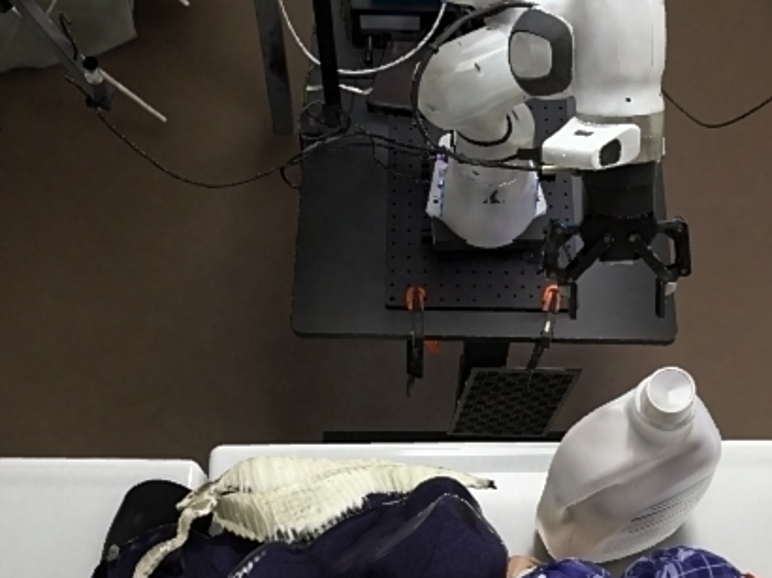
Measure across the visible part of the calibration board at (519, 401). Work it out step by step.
Real span ~ 19.3 cm
Opposite edges: (459, 399), (564, 403)
Apparent span = sqrt((564 - 459)**2 + (403 - 399)**2) = 105 px
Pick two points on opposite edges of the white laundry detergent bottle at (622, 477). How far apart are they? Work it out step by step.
Real span ~ 21.0 cm
Opposite edges: (538, 530), (713, 422)
Apparent span = sqrt((713 - 538)**2 + (530 - 422)**2) = 206 px
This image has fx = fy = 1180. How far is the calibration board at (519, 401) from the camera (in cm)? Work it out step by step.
Depth = focal length * real span / apparent span = 1180 * 19.3 / 105 = 216.9 cm
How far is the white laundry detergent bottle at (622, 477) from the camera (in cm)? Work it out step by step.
Depth = focal length * real span / apparent span = 1180 * 21.0 / 206 = 120.3 cm
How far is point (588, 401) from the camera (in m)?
2.635
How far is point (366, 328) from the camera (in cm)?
181.7
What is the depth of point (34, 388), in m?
2.582
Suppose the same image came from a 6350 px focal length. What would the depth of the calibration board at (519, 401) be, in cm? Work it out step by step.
Depth = focal length * real span / apparent span = 6350 * 19.3 / 105 = 1167.2 cm
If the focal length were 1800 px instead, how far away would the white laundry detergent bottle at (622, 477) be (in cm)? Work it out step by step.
Depth = focal length * real span / apparent span = 1800 * 21.0 / 206 = 183.5 cm
